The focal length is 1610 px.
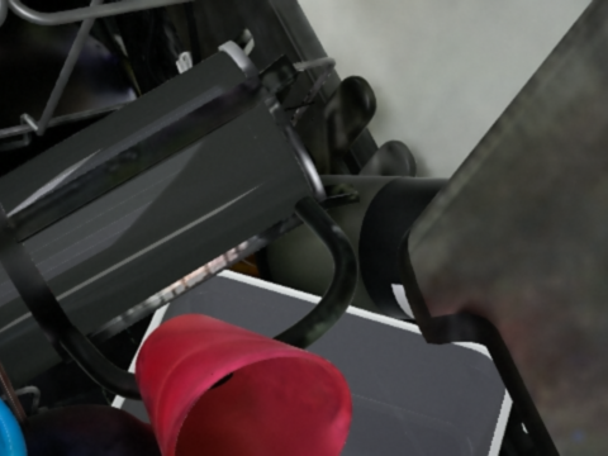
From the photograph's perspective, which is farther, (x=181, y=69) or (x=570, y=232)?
(x=181, y=69)

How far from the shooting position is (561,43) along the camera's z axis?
1.732 ft

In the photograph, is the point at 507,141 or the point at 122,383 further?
the point at 122,383

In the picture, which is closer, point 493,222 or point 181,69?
point 493,222

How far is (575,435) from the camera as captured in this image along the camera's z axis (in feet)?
1.760

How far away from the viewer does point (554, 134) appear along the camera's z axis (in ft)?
1.728

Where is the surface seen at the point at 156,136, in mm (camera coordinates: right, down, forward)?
(-69, -43, 756)

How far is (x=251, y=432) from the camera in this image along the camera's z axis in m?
0.705

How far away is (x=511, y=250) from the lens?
1.815 feet

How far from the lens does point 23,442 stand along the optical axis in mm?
606

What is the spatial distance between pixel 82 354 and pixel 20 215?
7.0 cm

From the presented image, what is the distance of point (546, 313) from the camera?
541mm

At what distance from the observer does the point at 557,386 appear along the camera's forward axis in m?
0.541

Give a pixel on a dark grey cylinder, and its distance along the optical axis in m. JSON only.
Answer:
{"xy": [169, 190], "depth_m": 0.754}

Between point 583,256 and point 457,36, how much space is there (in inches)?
14.53

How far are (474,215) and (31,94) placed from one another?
1.629ft

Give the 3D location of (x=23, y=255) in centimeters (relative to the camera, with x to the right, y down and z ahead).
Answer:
(-12.9, 1.3, 74.3)

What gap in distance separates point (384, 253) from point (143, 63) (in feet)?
1.081
